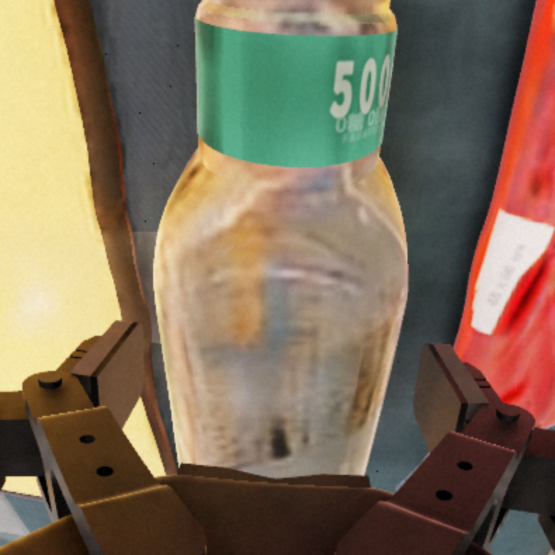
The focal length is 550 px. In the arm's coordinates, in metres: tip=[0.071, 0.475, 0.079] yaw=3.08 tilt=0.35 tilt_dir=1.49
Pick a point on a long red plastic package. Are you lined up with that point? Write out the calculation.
Long red plastic package: pixel (536, 221)
Where the gripper would land: (286, 284)
Gap right in the image ≈ 0.070 m
Gap up in the image ≈ 0.039 m
Image right, in the arm's axes = (cos(yaw), sin(yaw)) = (cos(3.08), sin(3.08)) = (-0.998, 0.062)
Image up, in the arm's axes = (-sin(yaw), cos(yaw)) = (-0.062, -0.998)
Move = gap right · image right + gap up · image up = 0.070 · (-0.998, 0.062) + 0.039 · (-0.062, -0.998) = (-0.072, -0.035) m
Goal = tip + move = (0.071, 0.475) + (-0.072, -0.035) = (-0.001, 0.440) m
Length of the move = √((-0.072)² + (-0.035)²) = 0.080 m
Lined up (within 0.02 m)? 0.080 ≥ 0.02, so no
